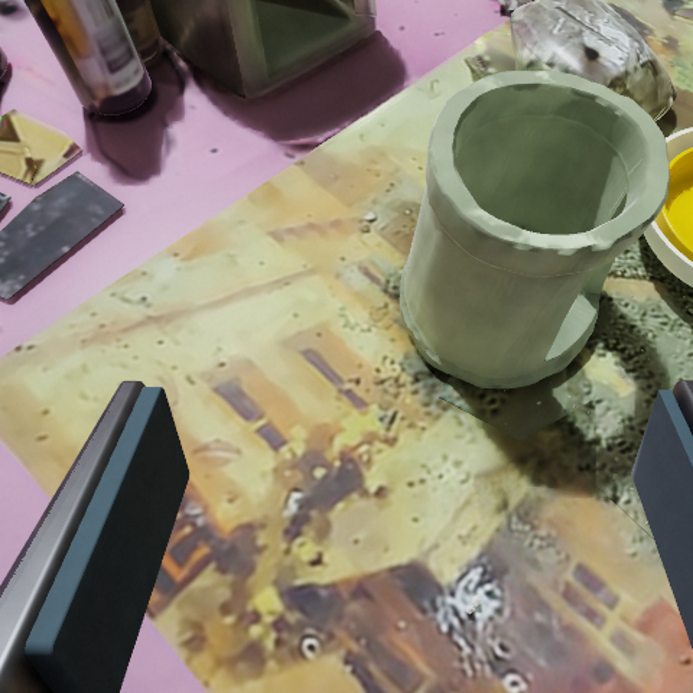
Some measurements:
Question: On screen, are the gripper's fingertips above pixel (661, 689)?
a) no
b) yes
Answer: b

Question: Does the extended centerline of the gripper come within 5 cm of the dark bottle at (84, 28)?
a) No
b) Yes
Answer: a

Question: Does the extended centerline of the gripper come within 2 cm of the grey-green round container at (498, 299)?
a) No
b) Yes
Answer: a

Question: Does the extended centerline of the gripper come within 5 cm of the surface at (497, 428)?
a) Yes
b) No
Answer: b

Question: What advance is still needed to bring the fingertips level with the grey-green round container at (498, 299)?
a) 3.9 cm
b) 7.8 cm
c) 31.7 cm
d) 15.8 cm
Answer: b

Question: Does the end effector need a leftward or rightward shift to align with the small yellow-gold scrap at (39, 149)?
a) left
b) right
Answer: a

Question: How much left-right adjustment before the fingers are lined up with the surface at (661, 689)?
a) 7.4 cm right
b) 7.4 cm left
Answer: a

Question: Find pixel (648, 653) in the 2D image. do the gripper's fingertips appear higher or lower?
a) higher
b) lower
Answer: a

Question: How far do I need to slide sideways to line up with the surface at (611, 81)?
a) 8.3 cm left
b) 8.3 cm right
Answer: b

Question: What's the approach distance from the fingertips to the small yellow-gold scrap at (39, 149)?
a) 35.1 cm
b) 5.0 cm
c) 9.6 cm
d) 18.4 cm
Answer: d

